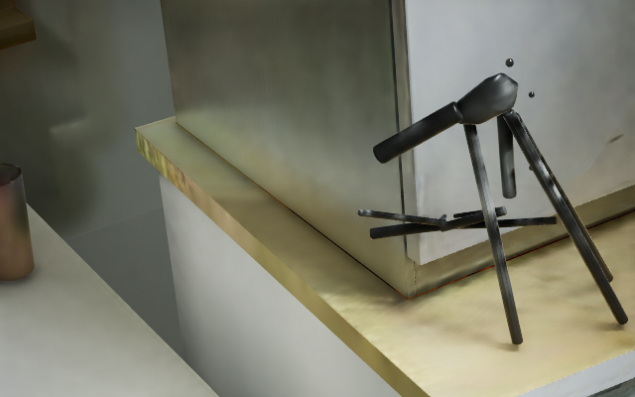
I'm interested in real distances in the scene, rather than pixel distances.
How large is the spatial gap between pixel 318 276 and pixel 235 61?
0.808 feet

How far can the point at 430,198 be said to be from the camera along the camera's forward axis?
1.58 m

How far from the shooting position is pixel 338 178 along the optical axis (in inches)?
66.55

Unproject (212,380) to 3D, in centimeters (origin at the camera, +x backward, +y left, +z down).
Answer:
(-205.0, 11.4, 19.8)

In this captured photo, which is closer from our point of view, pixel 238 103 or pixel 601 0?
pixel 601 0

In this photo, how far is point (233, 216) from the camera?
1.80 m

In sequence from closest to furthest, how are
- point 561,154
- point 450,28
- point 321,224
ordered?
point 450,28
point 561,154
point 321,224

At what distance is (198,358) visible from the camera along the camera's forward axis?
2.07 m

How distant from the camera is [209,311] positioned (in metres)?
1.99

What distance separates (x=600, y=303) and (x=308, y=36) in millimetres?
345

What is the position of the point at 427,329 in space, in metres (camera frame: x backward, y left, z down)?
(-1.603, -0.093, 0.111)

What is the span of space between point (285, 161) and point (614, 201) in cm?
31.0

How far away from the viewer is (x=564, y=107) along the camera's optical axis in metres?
1.62

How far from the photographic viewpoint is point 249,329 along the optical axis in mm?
1893

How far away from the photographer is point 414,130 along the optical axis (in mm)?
1483

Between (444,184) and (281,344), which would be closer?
(444,184)

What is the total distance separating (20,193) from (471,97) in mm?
737
